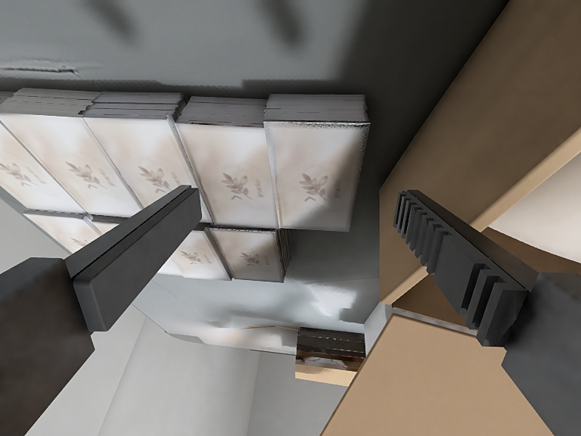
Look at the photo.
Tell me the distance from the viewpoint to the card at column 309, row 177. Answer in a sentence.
The card at column 309, row 177 sits 16.5 centimeters from the camera.
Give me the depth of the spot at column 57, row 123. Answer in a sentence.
Looking through the camera, the spot at column 57, row 123 is about 15.4 centimeters away.
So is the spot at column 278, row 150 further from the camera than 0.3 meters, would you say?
No.
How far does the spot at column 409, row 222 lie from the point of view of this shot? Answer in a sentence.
Relative to the camera, the spot at column 409, row 222 sits at a depth of 8.3 centimeters.
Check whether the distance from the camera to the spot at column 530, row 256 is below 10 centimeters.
No.
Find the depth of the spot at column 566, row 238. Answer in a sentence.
The distance from the camera to the spot at column 566, row 238 is 12.9 centimeters.
